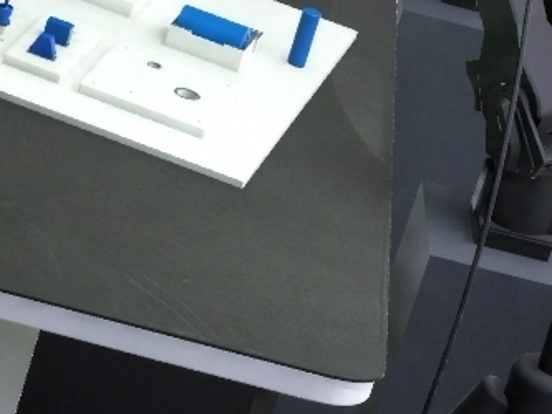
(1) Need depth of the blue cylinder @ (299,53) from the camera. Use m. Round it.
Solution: 3.3
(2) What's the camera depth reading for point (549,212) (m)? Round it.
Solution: 3.1
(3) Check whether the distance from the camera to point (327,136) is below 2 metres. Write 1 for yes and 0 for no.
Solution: 0
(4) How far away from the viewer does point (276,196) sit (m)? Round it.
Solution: 3.1
